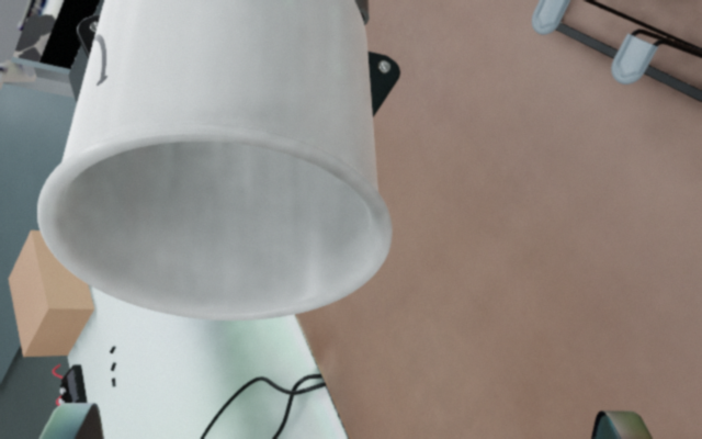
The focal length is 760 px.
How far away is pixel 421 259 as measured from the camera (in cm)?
73.8

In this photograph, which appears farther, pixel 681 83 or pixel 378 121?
pixel 378 121

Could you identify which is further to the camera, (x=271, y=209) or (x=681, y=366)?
(x=681, y=366)

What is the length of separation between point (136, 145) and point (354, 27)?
3.45 inches

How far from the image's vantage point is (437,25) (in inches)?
29.48

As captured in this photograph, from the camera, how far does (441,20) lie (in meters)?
0.745

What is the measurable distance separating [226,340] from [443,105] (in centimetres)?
46.5

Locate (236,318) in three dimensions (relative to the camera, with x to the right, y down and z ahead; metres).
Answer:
(-0.038, 0.033, 0.253)

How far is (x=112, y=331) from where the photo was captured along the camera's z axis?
1.283 m

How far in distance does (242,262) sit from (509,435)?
452 mm

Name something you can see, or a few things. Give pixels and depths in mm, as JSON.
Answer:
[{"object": "black electronic component", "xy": [74, 378], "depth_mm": 1348}, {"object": "white cup", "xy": [238, 209], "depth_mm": 272}, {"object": "black rack", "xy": [625, 59], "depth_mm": 429}]

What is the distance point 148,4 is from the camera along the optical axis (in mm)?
209

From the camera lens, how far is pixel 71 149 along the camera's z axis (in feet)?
0.641

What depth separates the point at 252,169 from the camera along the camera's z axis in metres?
0.282

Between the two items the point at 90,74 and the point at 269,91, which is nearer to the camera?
the point at 269,91

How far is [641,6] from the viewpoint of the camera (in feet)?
1.919

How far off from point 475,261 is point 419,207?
0.089m

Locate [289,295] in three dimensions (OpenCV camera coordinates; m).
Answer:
(-0.020, 0.025, 0.250)
